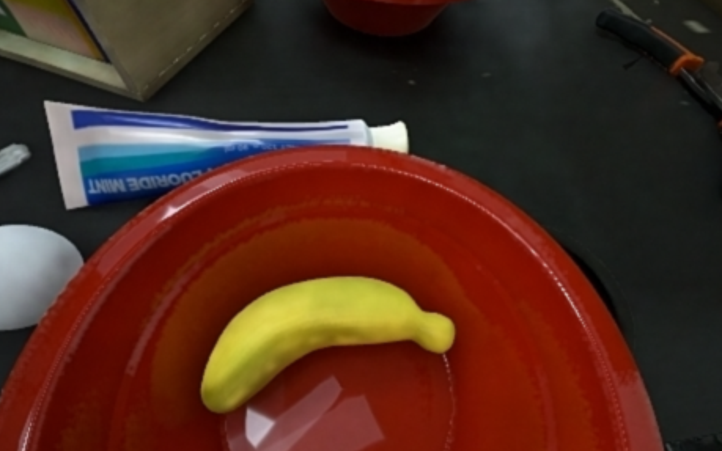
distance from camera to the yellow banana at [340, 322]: 11.8 cm
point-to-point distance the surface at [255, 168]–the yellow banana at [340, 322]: 6.5 cm
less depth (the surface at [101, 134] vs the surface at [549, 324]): the surface at [549, 324]
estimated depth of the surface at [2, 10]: 19.9 cm
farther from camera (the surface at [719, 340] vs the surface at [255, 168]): the surface at [719, 340]
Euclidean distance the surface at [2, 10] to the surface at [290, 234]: 24.7 cm
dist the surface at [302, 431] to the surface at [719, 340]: 20.0 cm
